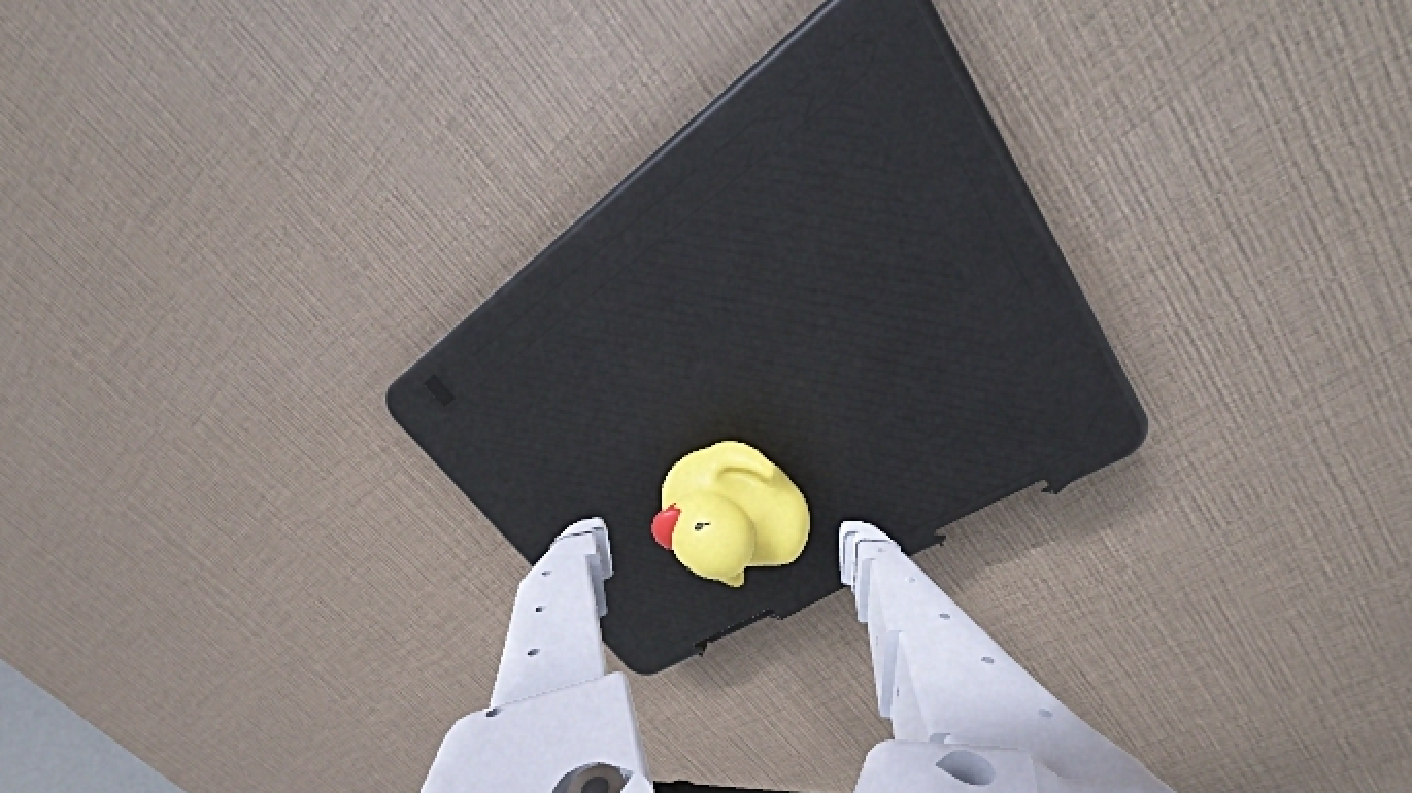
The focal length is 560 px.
how wide would u say the yellow duck at pixel (726, 499) is
A. 5.0 centimeters
B. 3.1 centimeters
C. 7.9 centimeters
B
